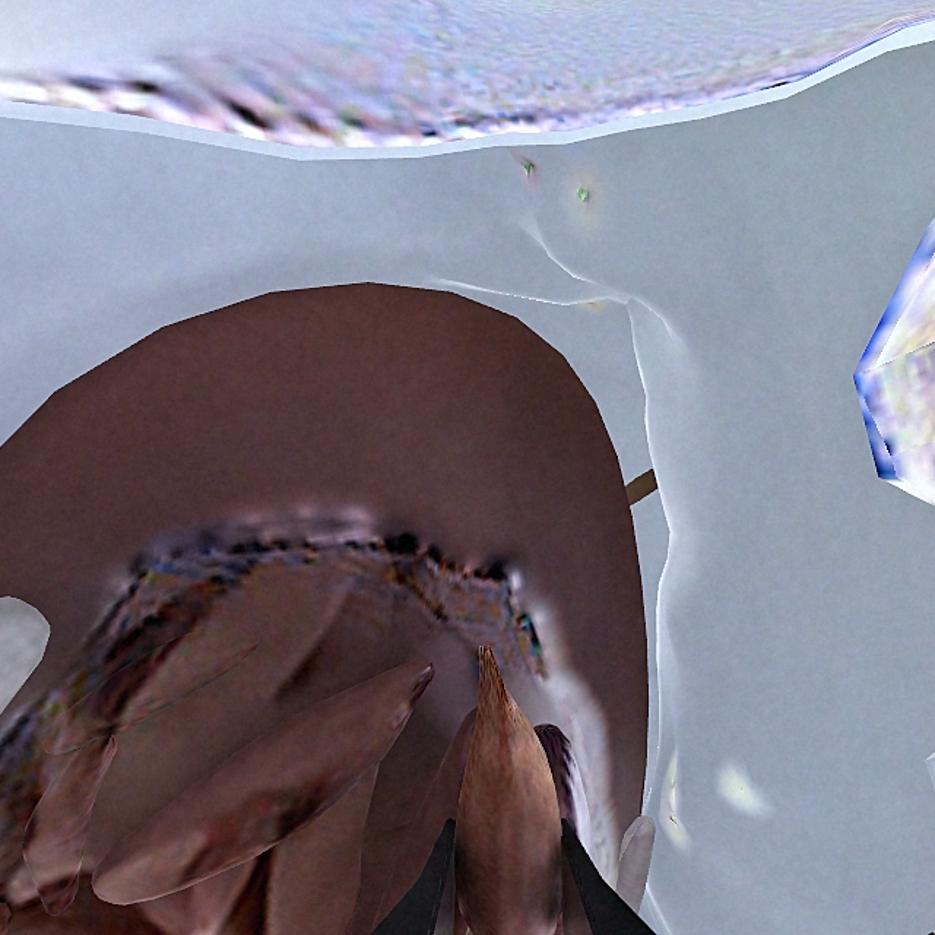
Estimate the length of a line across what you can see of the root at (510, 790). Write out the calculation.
Actual span ≈ 2.5 cm
Edges: (462, 790), (555, 790)
Apparent span = 555 − 462 = 93 px
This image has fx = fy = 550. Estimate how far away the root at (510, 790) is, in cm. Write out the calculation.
Distance from the camera = focal length × actual span / apparent span = 550 × 2.5 / 93 = 14.8 cm
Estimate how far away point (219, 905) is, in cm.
14.8
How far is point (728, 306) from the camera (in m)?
0.144
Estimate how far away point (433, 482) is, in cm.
17.5
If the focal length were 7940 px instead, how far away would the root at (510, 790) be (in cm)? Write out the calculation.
Distance from the camera = focal length × actual span / apparent span = 7940 × 2.5 / 93 = 213.4 cm
